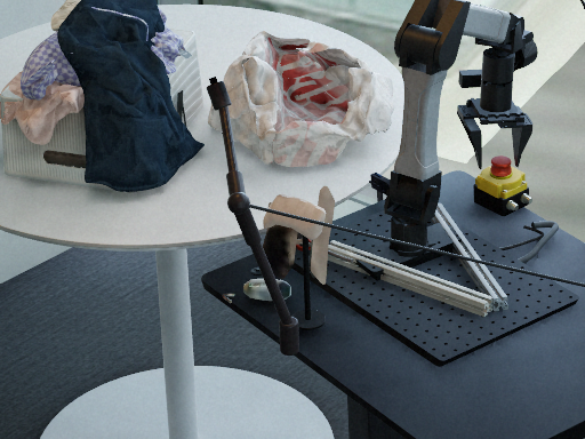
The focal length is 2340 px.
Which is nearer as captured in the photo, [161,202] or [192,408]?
[161,202]

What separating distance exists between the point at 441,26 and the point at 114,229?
74.3 cm

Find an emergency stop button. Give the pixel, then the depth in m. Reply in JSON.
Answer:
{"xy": [503, 192], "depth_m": 4.234}

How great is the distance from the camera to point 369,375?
382.5cm

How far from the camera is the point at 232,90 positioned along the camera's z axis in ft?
14.64

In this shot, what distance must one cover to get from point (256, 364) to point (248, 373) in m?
0.05

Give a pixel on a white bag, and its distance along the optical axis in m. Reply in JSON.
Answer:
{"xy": [290, 112], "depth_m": 4.542}

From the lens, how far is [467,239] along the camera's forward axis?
13.667 feet

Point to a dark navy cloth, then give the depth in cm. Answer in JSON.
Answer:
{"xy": [130, 116], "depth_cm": 428.9}

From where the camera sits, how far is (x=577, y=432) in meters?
3.69

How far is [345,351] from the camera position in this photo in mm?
3888

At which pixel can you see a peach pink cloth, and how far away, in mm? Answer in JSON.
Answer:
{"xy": [41, 113], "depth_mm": 4311}

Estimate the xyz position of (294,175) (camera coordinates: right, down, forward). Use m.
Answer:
(0.003, -0.083, 4.408)

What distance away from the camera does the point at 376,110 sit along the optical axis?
443.3 cm

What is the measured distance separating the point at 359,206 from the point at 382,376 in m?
2.05

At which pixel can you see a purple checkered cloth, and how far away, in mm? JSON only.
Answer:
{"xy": [51, 56], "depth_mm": 4343}

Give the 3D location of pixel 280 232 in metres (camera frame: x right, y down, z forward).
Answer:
(-0.020, 0.022, 3.905)

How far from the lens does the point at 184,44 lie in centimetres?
453.8

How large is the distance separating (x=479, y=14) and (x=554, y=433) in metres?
0.79

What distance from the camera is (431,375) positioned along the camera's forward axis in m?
3.82

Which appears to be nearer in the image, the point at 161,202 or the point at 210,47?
the point at 161,202

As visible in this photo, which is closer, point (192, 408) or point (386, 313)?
point (386, 313)
